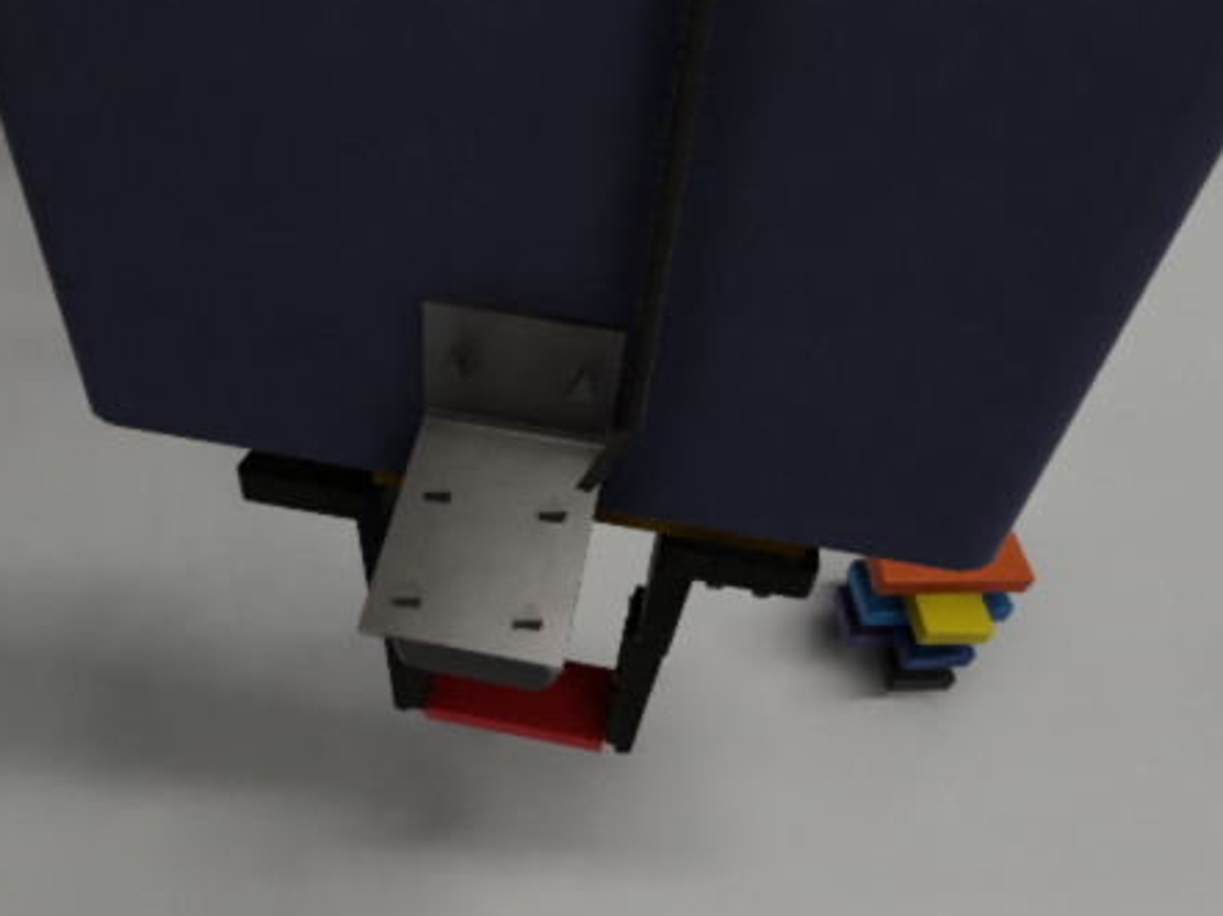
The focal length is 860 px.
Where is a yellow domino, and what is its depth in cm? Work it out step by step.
Position in the image: (936, 612)
Edge pixels: (910, 618), (990, 618)
Span in the image = 990 - 910 = 80 px
Real span ≈ 2.1 cm
Depth = focal length · real span / span in the image = 860 · 2.1 / 80 = 22.6 cm
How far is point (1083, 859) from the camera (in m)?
0.234
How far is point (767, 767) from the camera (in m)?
0.247
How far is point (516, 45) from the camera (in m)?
0.094
